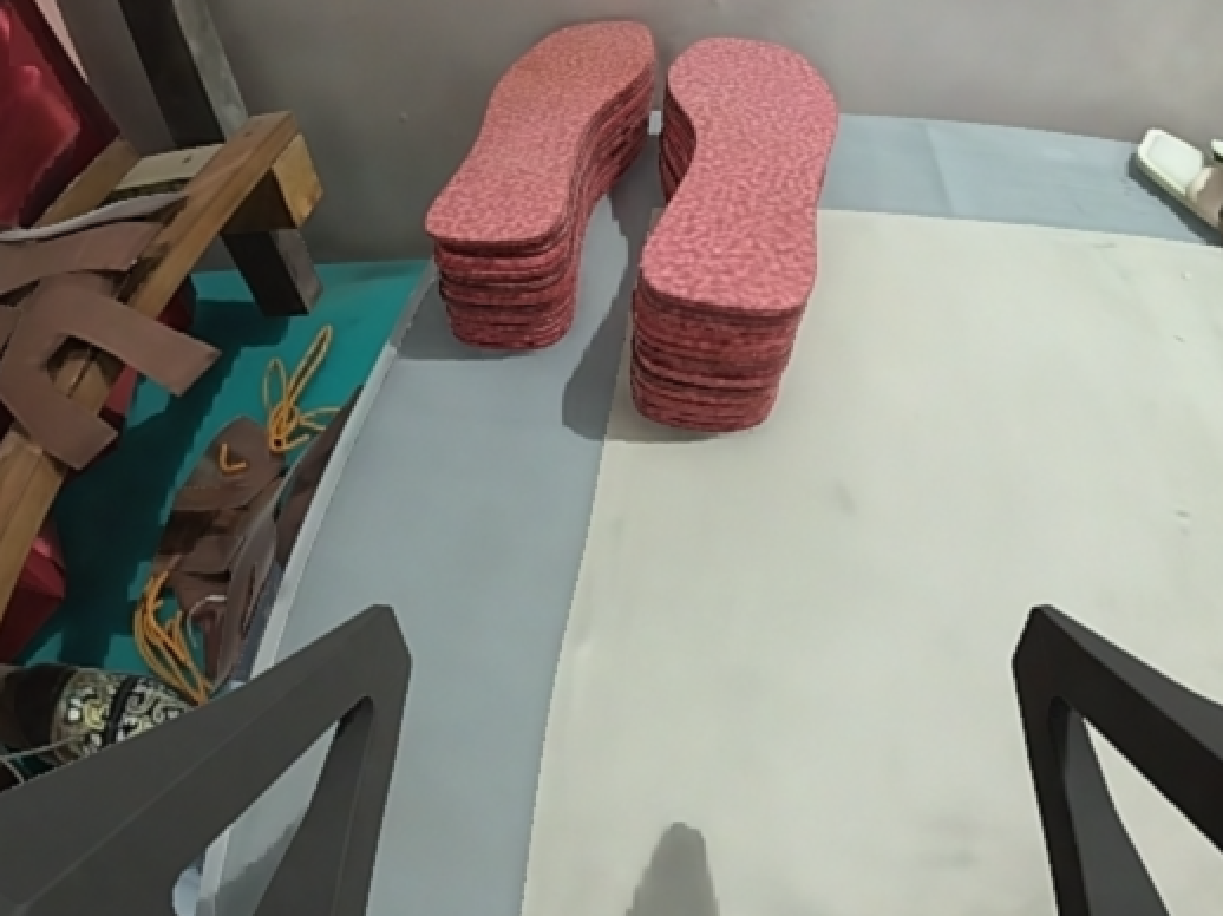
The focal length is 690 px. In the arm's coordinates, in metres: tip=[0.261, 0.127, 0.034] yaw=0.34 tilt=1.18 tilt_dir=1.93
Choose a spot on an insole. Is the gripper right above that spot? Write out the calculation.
Insole: at (780, 131)
Going straight down, the gripper lands at: (721, 772)
Gap right in the picture ≈ 0.030 m
Gap up in the picture ≈ 0.255 m
Picture right, in the arm's axes = (cos(yaw), sin(yaw)) = (cos(0.34), sin(0.34)) = (0.943, 0.333)
Picture up, in the arm's axes = (-sin(yaw), cos(yaw)) = (-0.333, 0.943)
Move = gap right · picture right + gap up · picture up = 0.030 · (0.943, 0.333) + 0.255 · (-0.333, 0.943) = (-0.057, 0.250) m
Target = tip + move = (0.261, 0.127) + (-0.057, 0.250) = (0.204, 0.377) m
Distance to move = √((-0.057)² + 0.250²) = 0.256 m
Lined up (within 0.02 m)? 0.256 ≥ 0.02, so no
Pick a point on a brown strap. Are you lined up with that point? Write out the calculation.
Brown strap: at (43, 407)
Going straight down, the gripper lands at: (721, 772)
Gap right in the picture ≈ -0.298 m
Gap up in the picture ≈ 0.093 m
Picture right, in the arm's axes = (cos(yaw), sin(yaw)) = (cos(0.34), sin(0.34)) = (0.943, 0.333)
Picture up, in the arm's axes = (-sin(yaw), cos(yaw)) = (-0.333, 0.943)
Move = gap right · picture right + gap up · picture up = -0.298 · (0.943, 0.333) + 0.093 · (-0.333, 0.943) = (-0.312, -0.012) m
Target = tip + move = (0.261, 0.127) + (-0.312, -0.012) = (-0.051, 0.115) m
Distance to move = √((-0.312)² + (-0.012)²) = 0.312 m
Lined up (within 0.02 m)? 0.312 ≥ 0.02, so no
